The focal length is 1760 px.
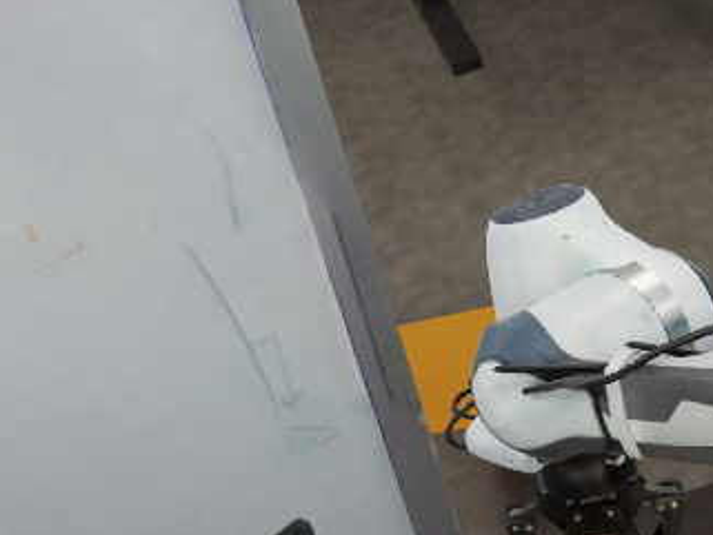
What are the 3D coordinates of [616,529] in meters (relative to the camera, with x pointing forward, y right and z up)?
(1.330, 0.198, -0.200)

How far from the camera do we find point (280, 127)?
5.613ft

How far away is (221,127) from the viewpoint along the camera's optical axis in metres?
1.692

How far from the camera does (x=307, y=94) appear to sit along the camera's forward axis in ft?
5.569

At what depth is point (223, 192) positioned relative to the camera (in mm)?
1728

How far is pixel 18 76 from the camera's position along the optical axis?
1.591 metres

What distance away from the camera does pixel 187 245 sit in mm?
1743

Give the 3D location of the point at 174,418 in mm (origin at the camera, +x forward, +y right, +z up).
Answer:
(1842, -191, -158)

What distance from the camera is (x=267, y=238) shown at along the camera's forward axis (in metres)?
1.774

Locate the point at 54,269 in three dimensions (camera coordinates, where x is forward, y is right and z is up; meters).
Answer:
(1.701, -0.291, -0.002)

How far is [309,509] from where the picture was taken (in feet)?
6.480

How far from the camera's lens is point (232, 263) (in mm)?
1773
